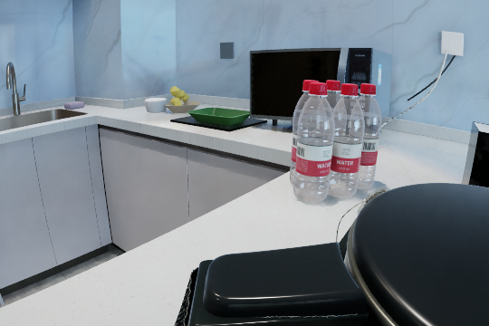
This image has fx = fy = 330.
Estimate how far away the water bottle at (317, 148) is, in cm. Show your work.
True size ≈ 5.9 cm
Opposite edges: (297, 146), (332, 150)
Apparent size = √((332 − 297)² + (150 − 146)²) = 35 px
Depth = focal length × true size ÷ apparent size = 330 × 5.9 ÷ 35 = 55.6 cm
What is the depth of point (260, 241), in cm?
43.6
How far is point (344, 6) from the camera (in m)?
1.170
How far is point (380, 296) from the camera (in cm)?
6.6
